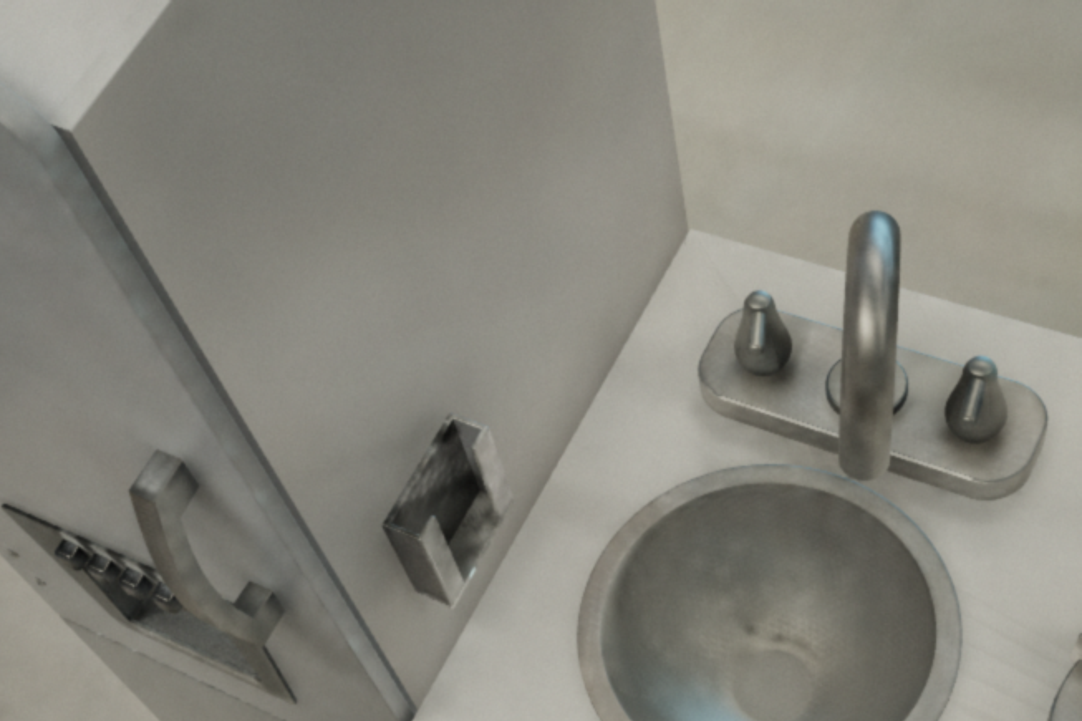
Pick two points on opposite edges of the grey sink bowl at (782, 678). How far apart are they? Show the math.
Physical span ≈ 16.4 cm
Edges: (577, 637), (962, 637)
Apparent span = 962 - 577 = 385 px
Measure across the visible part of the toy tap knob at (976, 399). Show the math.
Physical span ≈ 2.7 cm
Edges: (954, 388), (1007, 415)
Apparent span = √((1007 - 954)² + (415 - 388)²) = 59 px
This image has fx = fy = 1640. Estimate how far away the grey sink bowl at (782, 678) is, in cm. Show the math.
Distance from the camera = focal length × physical span / apparent span = 1640 × 16.4 / 385 = 69.9 cm
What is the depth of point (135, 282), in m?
0.460
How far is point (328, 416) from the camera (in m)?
0.575
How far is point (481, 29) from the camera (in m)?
0.579
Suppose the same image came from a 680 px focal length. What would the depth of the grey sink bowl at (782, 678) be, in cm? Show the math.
Distance from the camera = focal length × physical span / apparent span = 680 × 16.4 / 385 = 29.0 cm
